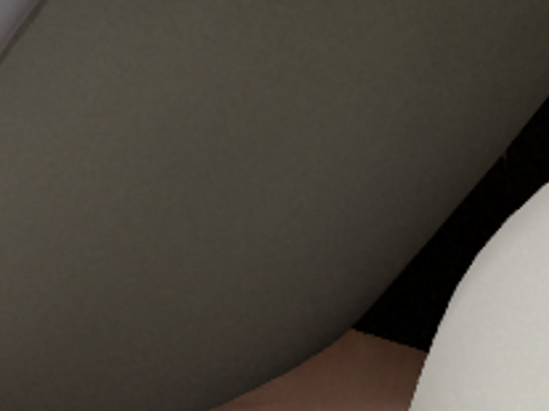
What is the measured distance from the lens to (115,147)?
1.60m

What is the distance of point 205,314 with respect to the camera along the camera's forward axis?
5.646ft

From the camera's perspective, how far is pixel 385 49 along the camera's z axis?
164.7cm

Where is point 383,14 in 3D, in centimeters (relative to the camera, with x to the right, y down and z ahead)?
(4.4, -7.7, 163.2)

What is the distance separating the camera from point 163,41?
156.7cm

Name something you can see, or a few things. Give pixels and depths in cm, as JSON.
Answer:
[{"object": "grey cushion", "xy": [147, 160], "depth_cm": 161.1}]

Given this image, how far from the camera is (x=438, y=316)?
2.01m

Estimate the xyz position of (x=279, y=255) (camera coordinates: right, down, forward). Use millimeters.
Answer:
(2, 21, 1714)

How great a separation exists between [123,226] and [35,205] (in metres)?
0.04

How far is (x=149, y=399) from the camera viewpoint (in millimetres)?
1764

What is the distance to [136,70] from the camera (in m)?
1.57

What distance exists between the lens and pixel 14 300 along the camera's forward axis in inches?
65.08

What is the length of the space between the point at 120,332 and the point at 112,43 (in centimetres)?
18.1
